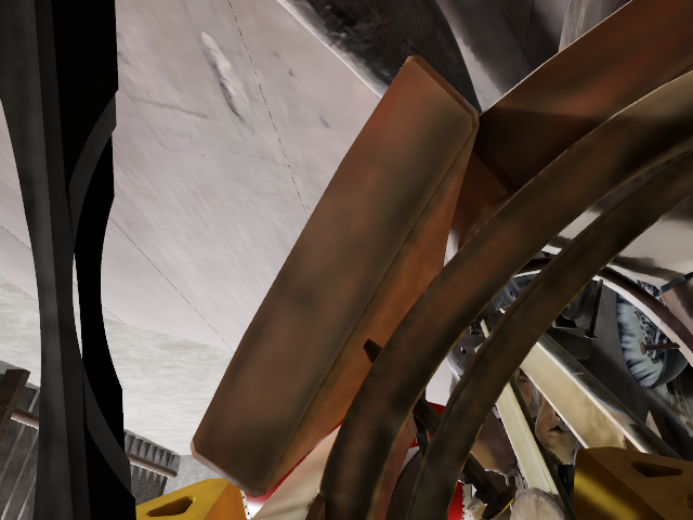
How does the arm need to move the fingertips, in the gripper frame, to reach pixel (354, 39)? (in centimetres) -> 0.3 to the left, 4.6 up and 39.3 forward
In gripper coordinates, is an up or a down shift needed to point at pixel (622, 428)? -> down
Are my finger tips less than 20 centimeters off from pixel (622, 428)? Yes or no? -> no
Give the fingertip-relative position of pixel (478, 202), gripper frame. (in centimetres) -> 0.9 to the right, 4.7 up and 0.6 forward
